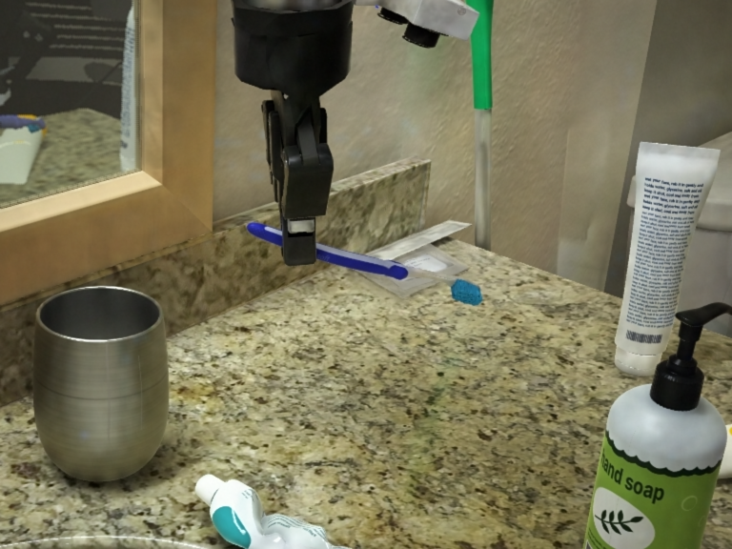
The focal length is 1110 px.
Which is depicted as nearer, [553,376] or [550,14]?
[553,376]

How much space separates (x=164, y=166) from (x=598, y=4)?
0.729 metres

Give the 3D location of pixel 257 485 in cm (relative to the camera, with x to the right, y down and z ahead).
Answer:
(-7.2, 14.0, 73.7)

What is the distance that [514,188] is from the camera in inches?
53.30

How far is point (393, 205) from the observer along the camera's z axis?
111.6 cm

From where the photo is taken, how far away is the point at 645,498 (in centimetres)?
61.8

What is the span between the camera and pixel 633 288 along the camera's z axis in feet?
2.927

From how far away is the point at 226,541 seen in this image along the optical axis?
26.83 inches

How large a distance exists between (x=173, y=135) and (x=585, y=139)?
0.762m

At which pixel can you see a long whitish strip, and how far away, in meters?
(433, 236), 1.138 meters

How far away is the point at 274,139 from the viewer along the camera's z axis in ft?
2.256

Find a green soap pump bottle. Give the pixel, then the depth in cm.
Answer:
(642, 452), 61.0 cm

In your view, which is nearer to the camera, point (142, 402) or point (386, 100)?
point (142, 402)

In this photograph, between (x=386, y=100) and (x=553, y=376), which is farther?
(x=386, y=100)

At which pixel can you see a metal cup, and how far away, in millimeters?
(79, 423), 691 millimeters

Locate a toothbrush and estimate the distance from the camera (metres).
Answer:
(380, 267), 0.762 metres

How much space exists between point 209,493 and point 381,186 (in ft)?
1.550

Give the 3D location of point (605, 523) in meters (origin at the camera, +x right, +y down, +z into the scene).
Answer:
(0.139, 0.144, 0.642)

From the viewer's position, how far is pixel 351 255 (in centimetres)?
75.1

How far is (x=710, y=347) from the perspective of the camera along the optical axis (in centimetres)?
97.5

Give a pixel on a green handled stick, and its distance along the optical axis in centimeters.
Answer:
(485, 6), 107.1 centimeters

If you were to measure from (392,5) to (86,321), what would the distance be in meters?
0.295
